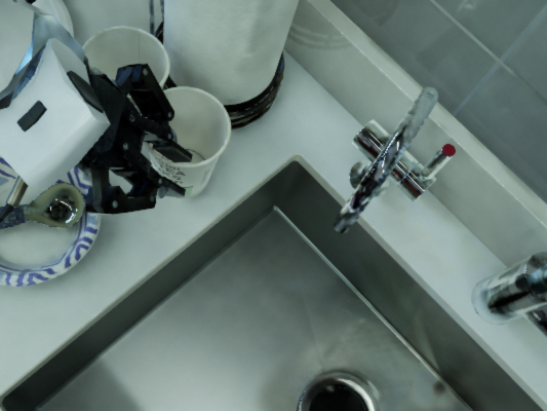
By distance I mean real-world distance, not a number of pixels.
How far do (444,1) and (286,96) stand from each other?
241mm

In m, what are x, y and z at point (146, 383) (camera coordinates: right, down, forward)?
(-0.160, 0.224, 0.760)

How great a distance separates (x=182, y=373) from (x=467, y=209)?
40.8 centimetres

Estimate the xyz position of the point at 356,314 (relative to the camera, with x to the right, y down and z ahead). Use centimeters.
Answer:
(11.5, 15.2, 83.9)

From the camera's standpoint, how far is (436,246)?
28.03 inches

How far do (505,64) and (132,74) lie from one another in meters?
0.340

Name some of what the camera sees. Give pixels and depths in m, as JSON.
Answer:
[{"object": "faucet", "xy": [421, 174], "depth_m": 0.640}]

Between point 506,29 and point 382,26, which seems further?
point 382,26

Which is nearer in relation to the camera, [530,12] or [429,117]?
[530,12]

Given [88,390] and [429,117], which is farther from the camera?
[88,390]

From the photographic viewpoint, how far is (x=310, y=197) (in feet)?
2.576

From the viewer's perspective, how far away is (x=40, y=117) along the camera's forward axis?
1.222 ft

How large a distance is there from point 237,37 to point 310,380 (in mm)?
458

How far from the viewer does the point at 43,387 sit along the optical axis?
694 mm

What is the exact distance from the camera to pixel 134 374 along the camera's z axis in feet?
2.500

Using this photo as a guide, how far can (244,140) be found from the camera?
0.721m

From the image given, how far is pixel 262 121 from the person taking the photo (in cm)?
73.4

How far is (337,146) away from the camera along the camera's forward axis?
2.425ft
